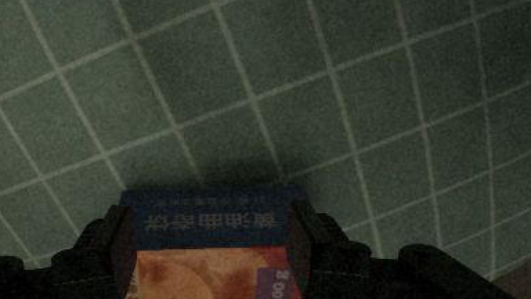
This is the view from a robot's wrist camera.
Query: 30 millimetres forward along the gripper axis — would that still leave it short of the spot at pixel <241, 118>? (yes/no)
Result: Yes.
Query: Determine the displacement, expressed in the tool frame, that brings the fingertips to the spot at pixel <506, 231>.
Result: Right by 192 millimetres, down by 54 millimetres, forward by 91 millimetres.
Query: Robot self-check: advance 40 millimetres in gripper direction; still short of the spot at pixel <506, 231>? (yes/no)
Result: Yes.
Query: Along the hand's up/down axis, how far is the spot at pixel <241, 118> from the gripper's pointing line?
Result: Up by 27 millimetres.
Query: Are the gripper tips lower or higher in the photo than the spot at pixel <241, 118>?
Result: Lower.
